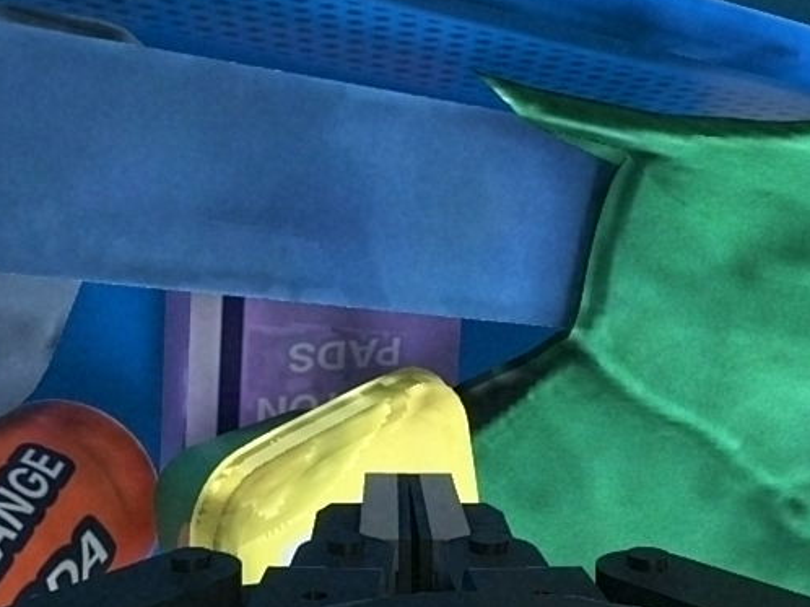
Of pixel 262,493 and the blue box seen at 252,160, the one the claw is nearest to is pixel 262,493.
Measured from the fingertips, pixel 693,90 is 182 millimeters away.
